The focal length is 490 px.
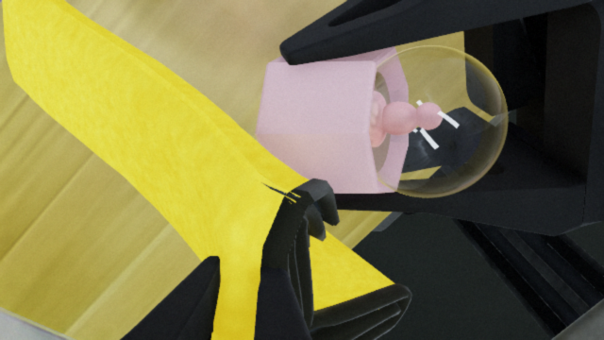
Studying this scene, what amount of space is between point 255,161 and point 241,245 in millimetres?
20

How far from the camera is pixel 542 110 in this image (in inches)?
7.48

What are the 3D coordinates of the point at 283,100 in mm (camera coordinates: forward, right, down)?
(135, -5, -19)

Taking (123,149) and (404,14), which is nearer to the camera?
(404,14)

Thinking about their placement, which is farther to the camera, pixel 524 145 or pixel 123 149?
pixel 524 145

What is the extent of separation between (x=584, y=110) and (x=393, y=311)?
78mm

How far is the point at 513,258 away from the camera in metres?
0.659

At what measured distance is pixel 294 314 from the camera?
2.80 inches

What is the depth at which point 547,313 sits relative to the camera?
0.568 m

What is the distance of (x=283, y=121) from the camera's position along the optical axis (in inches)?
5.25

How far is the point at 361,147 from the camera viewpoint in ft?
0.421

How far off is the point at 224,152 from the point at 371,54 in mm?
55

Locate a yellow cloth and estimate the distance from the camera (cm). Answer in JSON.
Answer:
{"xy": [251, 229], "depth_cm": 9.4}

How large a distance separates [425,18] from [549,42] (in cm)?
4.4

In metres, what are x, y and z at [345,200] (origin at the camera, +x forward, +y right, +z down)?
(0.157, 0.014, 0.010)

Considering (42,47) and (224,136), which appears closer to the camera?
(224,136)

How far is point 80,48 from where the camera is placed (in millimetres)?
150

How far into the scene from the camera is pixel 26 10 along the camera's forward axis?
171 mm
